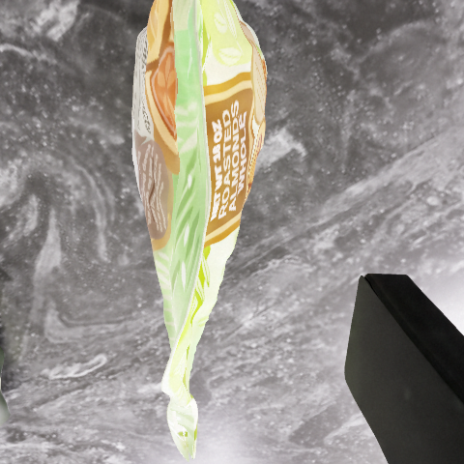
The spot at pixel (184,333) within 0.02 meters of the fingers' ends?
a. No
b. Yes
a
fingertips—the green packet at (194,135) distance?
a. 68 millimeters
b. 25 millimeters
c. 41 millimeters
c
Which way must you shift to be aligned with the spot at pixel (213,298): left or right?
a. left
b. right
b
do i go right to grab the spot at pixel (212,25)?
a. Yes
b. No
a
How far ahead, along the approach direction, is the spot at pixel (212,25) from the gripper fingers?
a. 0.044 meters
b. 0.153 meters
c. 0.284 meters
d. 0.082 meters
d
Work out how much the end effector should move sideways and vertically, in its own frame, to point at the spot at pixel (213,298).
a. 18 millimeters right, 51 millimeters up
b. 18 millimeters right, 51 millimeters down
b
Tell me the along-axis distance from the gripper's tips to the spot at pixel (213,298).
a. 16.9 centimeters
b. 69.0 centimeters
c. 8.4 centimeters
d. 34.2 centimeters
c
